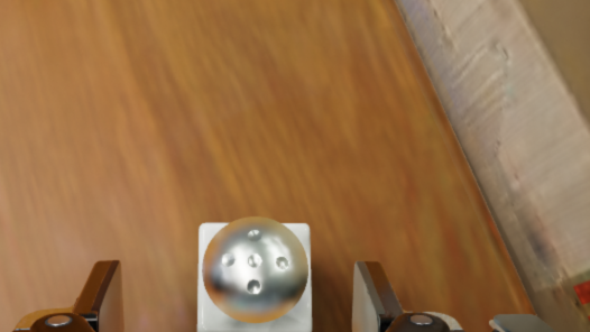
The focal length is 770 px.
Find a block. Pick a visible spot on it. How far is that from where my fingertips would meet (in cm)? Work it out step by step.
Where the fingertips would meet: pixel (238, 289), depth ≈ 21.1 cm
Block: pixel (242, 284), depth ≈ 17.4 cm
Forward = object depth − fingertip depth = 17.4 − 21.1 = -3.7 cm
Right of the fingertips ≈ 0.1 cm
Down from the fingertips ≈ -0.6 cm
Straight-line distance = √(forward² + right² + down²) = √((-3.7)² + 0.1² + (-0.6)²) = 3.7 cm
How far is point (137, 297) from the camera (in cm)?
25.3
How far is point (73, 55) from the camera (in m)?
0.277
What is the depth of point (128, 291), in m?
0.253
